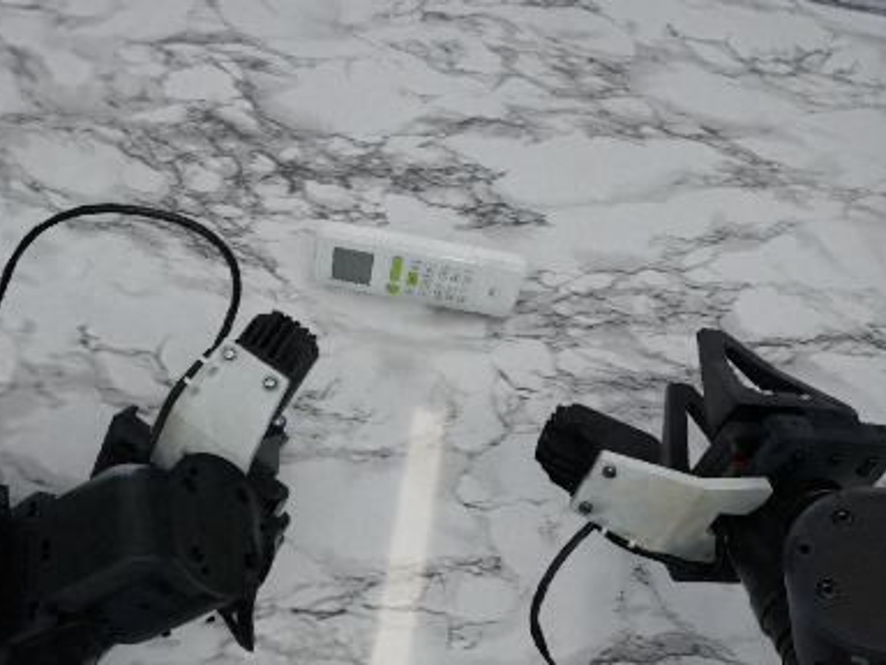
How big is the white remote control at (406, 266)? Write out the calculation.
True span: about 13.8 cm
Edges: (314, 250), (521, 287)
Span in the image = sqrt((521 - 314)^2 + (287 - 250)^2) = 210 px
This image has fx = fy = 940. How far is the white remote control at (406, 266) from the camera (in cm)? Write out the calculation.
Distance from the camera = focal length * true span / span in the image = 940 * 13.8 / 210 = 61.8 cm
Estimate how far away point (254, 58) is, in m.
0.754
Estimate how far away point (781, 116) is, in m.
0.783
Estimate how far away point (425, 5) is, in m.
0.809
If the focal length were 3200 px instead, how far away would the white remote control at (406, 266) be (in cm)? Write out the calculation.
Distance from the camera = focal length * true span / span in the image = 3200 * 13.8 / 210 = 210.3 cm
